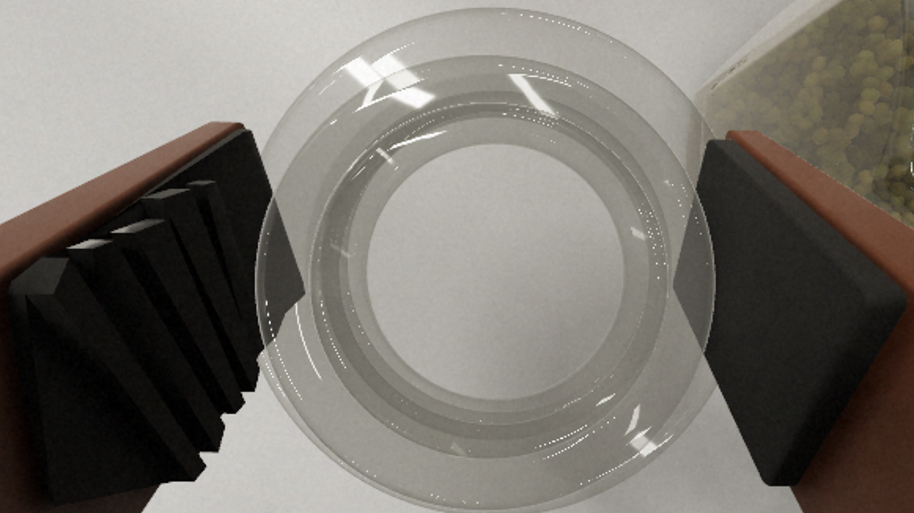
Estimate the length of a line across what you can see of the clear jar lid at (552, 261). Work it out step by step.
True span ≈ 5.6 cm
Opposite edges: (256, 263), (713, 260)
Apparent span = √((713 − 256)² + (263 − 260)²) = 457 px
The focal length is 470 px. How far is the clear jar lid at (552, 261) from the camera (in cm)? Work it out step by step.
Distance = focal length × true span ÷ apparent span = 470 × 5.6 ÷ 457 = 5.8 cm
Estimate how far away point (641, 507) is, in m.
0.22
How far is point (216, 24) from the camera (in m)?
0.20
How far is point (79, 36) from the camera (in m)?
0.19
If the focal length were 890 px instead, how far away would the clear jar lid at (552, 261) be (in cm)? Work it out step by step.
Distance = focal length × true span ÷ apparent span = 890 × 5.6 ÷ 457 = 10.9 cm
